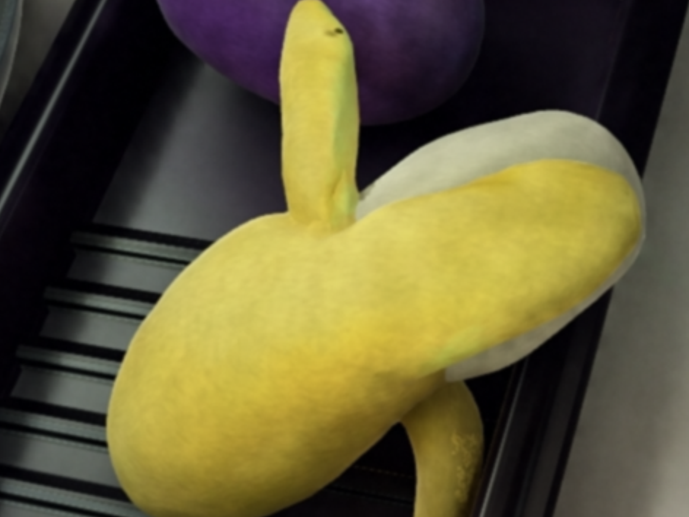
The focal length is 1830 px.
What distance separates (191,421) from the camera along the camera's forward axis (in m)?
0.363

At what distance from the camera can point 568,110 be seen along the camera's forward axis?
0.452m

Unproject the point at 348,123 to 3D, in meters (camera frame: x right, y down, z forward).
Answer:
(0.001, -0.027, 0.368)

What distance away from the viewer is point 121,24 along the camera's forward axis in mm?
462

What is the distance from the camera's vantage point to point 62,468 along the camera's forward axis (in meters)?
0.415

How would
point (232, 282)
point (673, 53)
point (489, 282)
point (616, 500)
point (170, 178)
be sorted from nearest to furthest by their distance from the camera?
point (489, 282) < point (232, 282) < point (616, 500) < point (673, 53) < point (170, 178)

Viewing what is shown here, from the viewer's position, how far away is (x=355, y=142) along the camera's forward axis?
371mm

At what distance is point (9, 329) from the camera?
0.430 meters

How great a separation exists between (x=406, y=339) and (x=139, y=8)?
0.542ft

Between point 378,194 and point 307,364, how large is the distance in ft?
0.128

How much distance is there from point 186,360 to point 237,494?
29 millimetres

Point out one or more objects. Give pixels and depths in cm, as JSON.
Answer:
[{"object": "yellow plush banana", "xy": [384, 304], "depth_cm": 34.2}]

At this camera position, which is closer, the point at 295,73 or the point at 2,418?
the point at 295,73

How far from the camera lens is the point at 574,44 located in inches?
18.28

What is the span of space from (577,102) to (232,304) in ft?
0.436

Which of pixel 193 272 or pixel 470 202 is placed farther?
pixel 193 272

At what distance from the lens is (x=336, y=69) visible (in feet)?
1.226

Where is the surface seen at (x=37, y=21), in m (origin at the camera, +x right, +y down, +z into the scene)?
(-0.085, -0.066, 0.507)
